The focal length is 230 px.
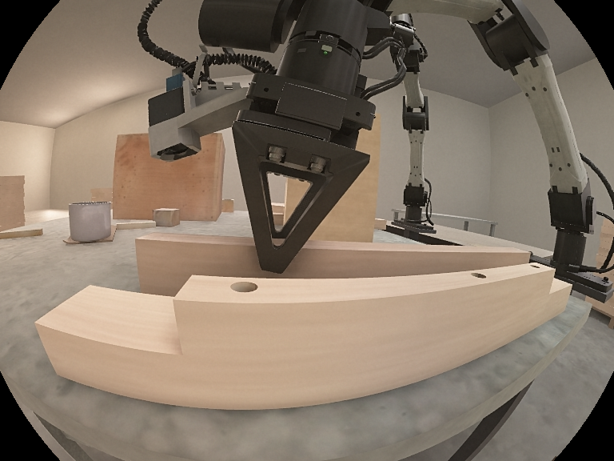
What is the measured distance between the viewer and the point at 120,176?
476mm

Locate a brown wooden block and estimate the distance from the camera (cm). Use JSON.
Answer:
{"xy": [163, 214], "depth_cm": 43.8}

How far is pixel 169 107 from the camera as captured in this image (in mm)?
121

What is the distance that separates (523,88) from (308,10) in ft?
0.996

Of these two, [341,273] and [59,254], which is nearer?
[341,273]

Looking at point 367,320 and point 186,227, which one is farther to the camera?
point 186,227

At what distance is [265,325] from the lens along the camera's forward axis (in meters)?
0.064

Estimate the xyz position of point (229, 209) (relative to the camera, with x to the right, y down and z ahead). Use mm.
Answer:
(-301, -82, 861)

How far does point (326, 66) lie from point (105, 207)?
365mm

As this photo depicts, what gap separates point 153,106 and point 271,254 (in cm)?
13.1

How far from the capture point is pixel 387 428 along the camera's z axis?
0.061m

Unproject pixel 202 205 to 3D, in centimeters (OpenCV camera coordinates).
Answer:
(-27.3, -6.6, 56.5)

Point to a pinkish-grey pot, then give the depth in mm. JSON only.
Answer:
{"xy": [96, 227], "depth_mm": 250}

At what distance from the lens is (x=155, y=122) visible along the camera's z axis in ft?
0.399

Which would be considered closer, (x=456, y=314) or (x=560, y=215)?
(x=456, y=314)

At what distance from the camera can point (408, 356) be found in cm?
7.9

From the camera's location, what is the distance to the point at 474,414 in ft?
0.207

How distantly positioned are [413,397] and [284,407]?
0.056 meters

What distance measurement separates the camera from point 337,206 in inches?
13.65
